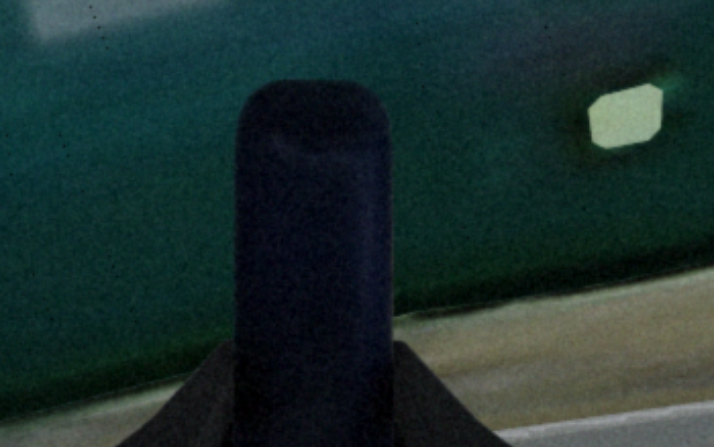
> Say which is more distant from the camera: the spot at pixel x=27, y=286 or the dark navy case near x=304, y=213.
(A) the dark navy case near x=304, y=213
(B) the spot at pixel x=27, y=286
B
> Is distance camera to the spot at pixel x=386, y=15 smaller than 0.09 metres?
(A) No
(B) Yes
A
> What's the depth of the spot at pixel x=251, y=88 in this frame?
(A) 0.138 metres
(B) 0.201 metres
B
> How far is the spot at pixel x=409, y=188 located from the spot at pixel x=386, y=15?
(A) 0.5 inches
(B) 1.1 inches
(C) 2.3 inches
C
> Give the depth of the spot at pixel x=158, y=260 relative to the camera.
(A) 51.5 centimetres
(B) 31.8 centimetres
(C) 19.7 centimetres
C
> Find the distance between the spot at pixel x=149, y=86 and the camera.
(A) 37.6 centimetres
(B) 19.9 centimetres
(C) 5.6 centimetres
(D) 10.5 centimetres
B
